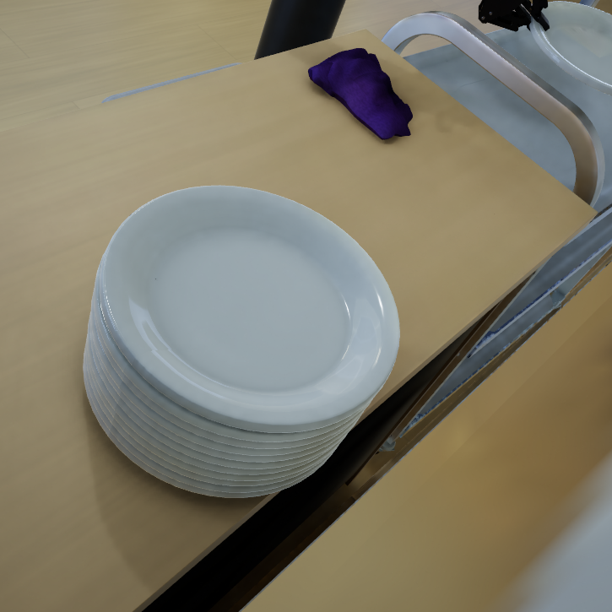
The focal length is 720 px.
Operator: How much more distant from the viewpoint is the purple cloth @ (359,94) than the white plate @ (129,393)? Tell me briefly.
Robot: Looks like 41.5 centimetres.
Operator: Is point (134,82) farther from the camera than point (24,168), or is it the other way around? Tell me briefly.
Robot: Point (134,82) is further.
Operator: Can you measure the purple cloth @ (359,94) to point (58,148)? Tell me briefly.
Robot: 35.7 centimetres
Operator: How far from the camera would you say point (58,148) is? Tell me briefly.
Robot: That's 64.5 centimetres.
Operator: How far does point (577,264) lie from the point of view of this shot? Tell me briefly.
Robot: It's roughly 144.7 centimetres from the lens.
